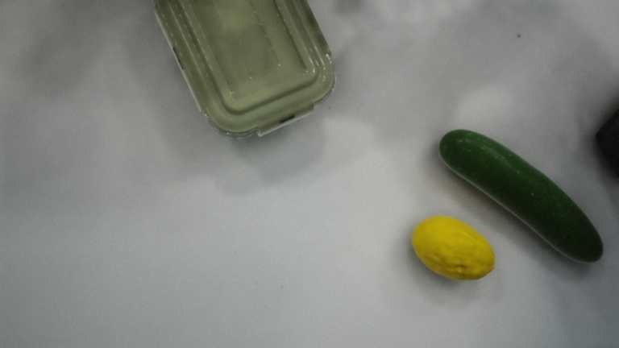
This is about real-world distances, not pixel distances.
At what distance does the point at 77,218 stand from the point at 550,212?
0.382m

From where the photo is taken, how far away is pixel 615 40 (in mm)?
407

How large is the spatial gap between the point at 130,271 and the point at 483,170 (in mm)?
296

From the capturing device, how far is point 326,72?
31.4cm

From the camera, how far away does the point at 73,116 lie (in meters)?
0.347

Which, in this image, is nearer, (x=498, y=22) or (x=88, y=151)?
(x=88, y=151)

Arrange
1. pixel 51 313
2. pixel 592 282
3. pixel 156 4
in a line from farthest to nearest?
pixel 592 282 > pixel 51 313 > pixel 156 4

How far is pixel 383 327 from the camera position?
35.8 centimetres

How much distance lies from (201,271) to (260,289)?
51mm

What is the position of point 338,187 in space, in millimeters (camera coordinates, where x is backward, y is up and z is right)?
(-365, -12, 25)

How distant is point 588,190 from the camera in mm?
390

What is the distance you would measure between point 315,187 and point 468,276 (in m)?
0.142

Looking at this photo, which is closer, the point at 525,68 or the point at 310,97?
the point at 310,97

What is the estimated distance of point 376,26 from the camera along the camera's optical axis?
1.254ft

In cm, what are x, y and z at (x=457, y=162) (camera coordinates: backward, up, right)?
(-34.8, 1.0, 12.2)

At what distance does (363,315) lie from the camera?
1.173 feet

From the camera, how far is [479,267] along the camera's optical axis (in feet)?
1.071
